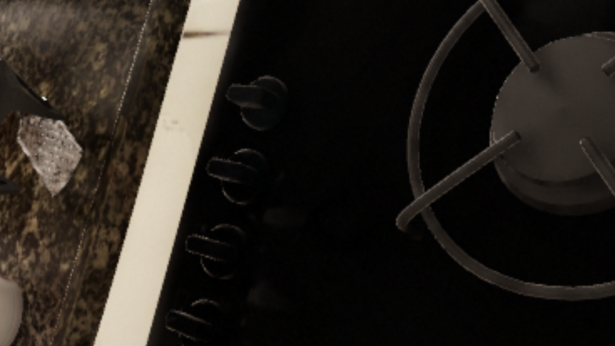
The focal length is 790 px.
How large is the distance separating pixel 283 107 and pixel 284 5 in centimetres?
8.2

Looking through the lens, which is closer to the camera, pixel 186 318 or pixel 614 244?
pixel 614 244

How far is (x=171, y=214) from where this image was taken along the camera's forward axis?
0.61m

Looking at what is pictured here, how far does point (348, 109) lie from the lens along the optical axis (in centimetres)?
52.3

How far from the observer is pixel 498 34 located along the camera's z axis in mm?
471

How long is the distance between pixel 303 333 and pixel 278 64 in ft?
0.65

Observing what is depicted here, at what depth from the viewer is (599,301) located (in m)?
0.40

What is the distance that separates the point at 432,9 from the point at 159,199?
260 mm

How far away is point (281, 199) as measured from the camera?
21.16 inches

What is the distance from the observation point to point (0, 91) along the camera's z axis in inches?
27.97

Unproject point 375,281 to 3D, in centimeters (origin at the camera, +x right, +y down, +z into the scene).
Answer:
(4.0, 6.6, 47.5)

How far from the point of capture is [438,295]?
0.45m

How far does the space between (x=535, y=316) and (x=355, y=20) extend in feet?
0.77

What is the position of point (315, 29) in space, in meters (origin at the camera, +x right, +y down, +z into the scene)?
(0.004, -0.100, 0.561)

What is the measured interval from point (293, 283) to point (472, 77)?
6.65 inches

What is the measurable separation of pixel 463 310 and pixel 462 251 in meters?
0.03

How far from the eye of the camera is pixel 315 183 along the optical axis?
20.61 inches

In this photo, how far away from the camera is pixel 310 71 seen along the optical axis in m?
0.55

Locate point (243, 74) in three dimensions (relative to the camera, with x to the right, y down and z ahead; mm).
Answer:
(-49, -73, 594)
